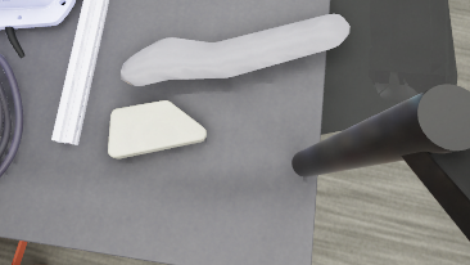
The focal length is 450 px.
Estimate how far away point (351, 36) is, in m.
0.56
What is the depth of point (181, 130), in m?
0.51
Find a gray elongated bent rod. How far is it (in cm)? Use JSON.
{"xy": [295, 44], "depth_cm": 50.6}
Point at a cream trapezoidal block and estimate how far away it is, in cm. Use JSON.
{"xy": [157, 122], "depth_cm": 51.0}
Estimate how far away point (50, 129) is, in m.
0.54
